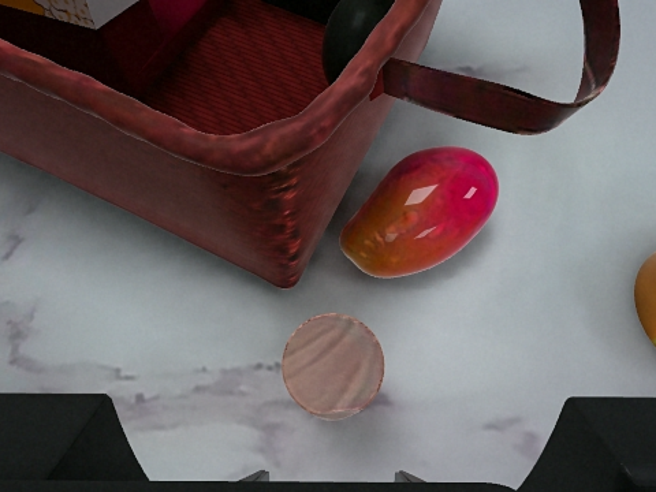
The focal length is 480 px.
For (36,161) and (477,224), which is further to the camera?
(36,161)

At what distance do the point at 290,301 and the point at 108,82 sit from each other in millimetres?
217

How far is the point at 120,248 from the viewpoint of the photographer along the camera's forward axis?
1.079 ft

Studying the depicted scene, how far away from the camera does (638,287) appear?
0.309m

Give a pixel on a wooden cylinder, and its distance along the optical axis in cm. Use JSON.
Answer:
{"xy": [313, 371], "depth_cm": 20.0}

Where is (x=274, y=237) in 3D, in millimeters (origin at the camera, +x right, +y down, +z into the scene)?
(-26, -4, 234)

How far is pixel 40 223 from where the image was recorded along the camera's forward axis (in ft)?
1.102

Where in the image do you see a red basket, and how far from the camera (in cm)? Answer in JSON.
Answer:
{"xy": [219, 118], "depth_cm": 36.1}

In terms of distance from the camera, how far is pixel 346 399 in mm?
196

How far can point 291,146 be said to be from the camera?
0.159 meters

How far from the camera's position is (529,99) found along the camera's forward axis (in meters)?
0.174

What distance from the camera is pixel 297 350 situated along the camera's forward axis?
0.668ft

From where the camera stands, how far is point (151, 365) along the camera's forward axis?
0.988 ft

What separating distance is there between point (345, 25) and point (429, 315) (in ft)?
0.625

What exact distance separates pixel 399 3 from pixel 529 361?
0.740 ft

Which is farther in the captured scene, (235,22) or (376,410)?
(235,22)

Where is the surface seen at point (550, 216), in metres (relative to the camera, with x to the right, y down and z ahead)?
(0.155, -0.020, 0.334)

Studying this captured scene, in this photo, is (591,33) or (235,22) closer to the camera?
(591,33)

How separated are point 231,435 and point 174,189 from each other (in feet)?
0.499
